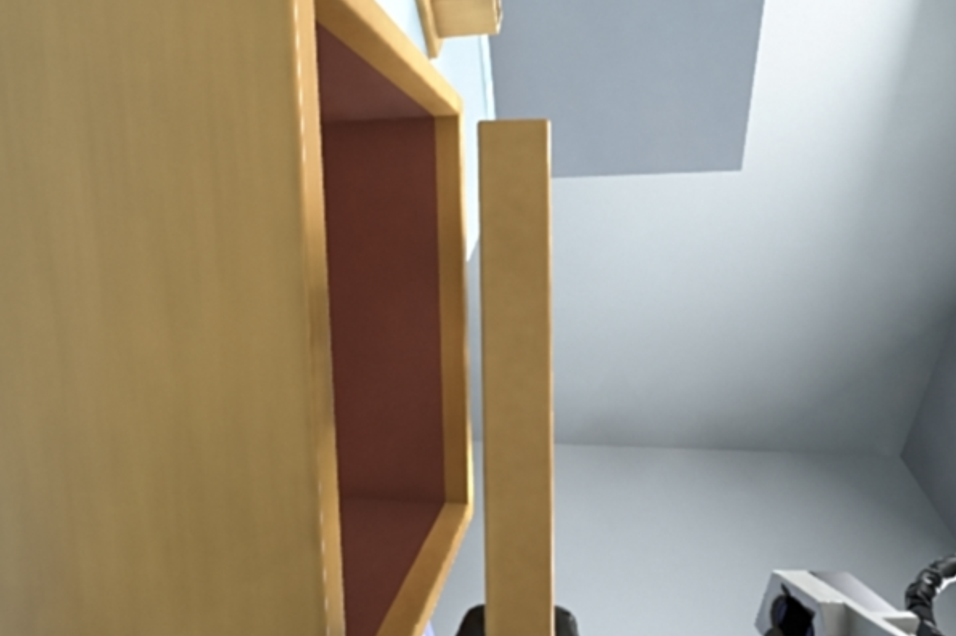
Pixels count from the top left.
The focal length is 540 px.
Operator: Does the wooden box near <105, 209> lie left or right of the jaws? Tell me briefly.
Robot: Left!
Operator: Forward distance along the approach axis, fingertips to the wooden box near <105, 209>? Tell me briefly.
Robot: About 2.7 cm.
